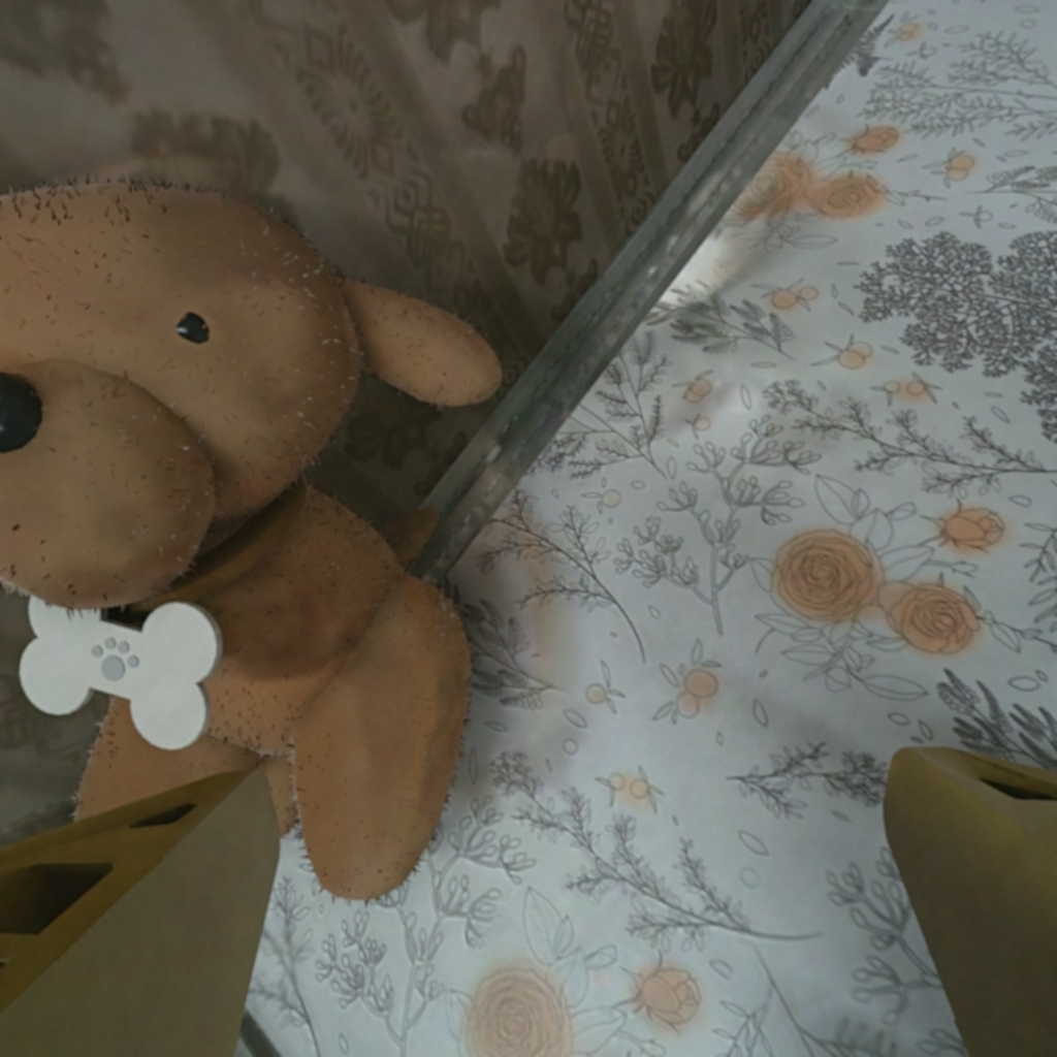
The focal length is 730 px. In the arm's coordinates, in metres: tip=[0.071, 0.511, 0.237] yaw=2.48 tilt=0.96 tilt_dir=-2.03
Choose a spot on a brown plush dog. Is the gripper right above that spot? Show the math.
Brown plush dog: pixel (200, 563)
Spot straight below the gripper: (728, 856)
Offset right in the picture ≈ -0.122 m
Offset up in the picture ≈ 0.077 m
Picture right, in the arm's axes = (cos(yaw), sin(yaw)) = (cos(2.48), sin(2.48)) = (-0.789, 0.614)
Picture up, in the arm's axes = (-sin(yaw), cos(yaw)) = (-0.614, -0.789)
Move = offset right × picture right + offset up × picture up = -0.122 × (-0.789, 0.614) + 0.077 × (-0.614, -0.789) = (0.049, -0.136) m
Goal = tip + move = (0.071, 0.511) + (0.049, -0.136) = (0.120, 0.375) m
Length of the move = √(0.049² + (-0.136)²) = 0.145 m
Lined up (within 0.02 m)? 0.145 ≥ 0.02, so no
